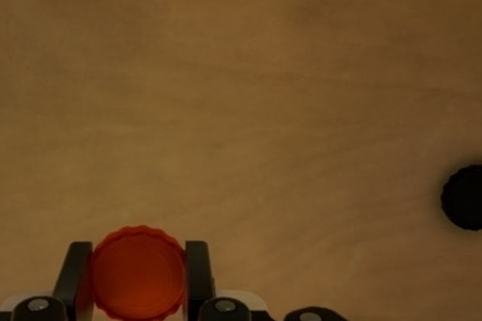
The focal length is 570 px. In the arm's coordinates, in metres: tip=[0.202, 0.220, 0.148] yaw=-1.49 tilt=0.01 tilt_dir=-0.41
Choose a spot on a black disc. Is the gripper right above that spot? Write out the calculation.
Black disc: at (471, 187)
Where the gripper would land: (145, 180)
Offset right in the picture ~ 0.150 m
Offset up in the picture ~ -0.001 m
Picture right, in the arm's axes = (cos(yaw), sin(yaw)) = (cos(-1.49), sin(-1.49)) = (0.081, -0.997)
Picture up, in the arm's axes = (-sin(yaw), cos(yaw)) = (0.997, 0.081)
Move = offset right * picture right + offset up * picture up = 0.150 * (0.081, -0.997) + (-0.001) * (0.997, 0.081) = (0.011, -0.150) m
Target = tip + move = (0.202, 0.220) + (0.011, -0.150) = (0.213, 0.070) m
Length of the move = sqrt(0.011**2 + (-0.150)**2) = 0.150 m
Lined up (within 0.02 m)? 0.150 >= 0.02, so no
